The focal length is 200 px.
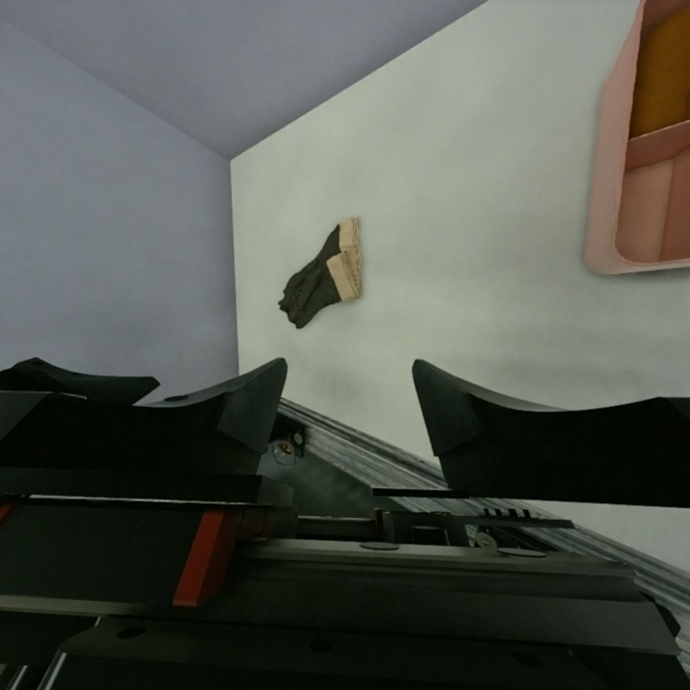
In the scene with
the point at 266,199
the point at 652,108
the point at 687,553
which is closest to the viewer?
the point at 652,108

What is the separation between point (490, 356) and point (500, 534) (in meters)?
0.289

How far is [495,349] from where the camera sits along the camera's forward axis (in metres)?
0.316

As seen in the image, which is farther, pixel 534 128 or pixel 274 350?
pixel 274 350

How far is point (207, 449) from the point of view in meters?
0.075

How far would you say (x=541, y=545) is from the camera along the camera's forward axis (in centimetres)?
30.7

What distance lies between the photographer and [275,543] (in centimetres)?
3.0

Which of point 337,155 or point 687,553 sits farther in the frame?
point 337,155

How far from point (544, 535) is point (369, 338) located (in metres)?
0.419

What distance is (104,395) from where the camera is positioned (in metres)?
0.246

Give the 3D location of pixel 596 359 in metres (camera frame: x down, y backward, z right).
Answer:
(0.019, -0.260, 0.322)

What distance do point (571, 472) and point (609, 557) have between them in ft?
1.622

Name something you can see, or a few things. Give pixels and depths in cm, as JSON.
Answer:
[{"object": "dark grey underwear", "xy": [313, 290], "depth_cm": 47.0}]

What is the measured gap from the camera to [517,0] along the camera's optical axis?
0.848 ft

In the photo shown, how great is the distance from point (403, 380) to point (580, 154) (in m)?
0.381

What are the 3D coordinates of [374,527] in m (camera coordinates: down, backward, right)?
(0.078, -0.086, 0.012)

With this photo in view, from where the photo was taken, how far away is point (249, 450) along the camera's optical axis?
10.4cm

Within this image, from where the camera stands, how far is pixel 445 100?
1.023ft
